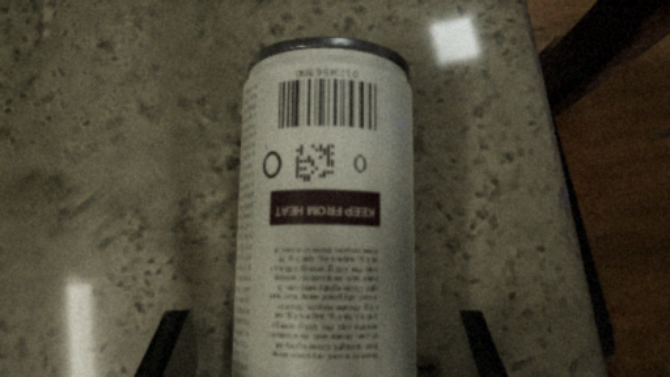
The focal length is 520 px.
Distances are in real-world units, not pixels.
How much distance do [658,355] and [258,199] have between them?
1131mm

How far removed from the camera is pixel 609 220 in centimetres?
104.9

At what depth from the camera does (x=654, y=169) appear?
106.7 cm

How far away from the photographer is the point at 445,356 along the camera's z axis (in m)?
0.178

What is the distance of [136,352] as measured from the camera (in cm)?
17.9

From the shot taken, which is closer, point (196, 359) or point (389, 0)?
point (196, 359)

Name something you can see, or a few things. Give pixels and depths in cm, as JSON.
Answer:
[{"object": "can", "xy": [291, 242], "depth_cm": 13.3}]

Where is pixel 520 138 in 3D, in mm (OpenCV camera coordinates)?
(69, -19, 191)

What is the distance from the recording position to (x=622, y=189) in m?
1.060

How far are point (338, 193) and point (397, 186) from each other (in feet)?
0.061

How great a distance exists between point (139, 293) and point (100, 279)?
15 mm

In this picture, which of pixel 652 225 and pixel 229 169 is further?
pixel 652 225

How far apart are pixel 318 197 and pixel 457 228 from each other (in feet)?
0.238

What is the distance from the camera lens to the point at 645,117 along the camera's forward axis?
3.562 feet

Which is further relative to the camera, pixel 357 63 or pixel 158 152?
pixel 158 152

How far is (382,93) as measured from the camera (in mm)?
143

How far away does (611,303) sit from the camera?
102.2cm

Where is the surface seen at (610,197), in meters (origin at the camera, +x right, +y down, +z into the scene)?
(0.565, 0.017, 1.057)
